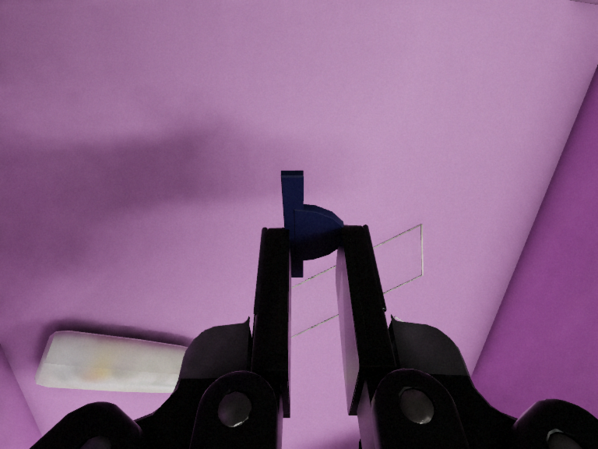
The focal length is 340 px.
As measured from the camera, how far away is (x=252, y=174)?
0.654 ft

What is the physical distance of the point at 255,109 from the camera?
0.184 meters

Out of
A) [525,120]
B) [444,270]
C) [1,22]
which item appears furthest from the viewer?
[444,270]

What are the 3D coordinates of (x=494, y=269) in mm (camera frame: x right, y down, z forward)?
(180, 41, 317)

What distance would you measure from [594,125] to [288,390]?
12.18 inches

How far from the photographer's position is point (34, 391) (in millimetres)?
216

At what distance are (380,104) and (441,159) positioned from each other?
0.067m

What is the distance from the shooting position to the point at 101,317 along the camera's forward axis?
209 mm

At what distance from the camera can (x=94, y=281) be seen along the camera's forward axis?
0.197m

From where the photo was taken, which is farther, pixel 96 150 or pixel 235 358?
pixel 96 150

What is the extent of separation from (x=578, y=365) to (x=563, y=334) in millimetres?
25

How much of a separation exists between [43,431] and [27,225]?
0.511 feet

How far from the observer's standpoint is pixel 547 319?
0.986 feet

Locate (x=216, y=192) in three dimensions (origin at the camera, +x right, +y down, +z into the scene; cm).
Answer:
(-4.8, -1.9, 19.7)

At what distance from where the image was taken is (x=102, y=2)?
0.144m

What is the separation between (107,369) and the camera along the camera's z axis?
19.6cm

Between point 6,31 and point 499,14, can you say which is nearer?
point 6,31

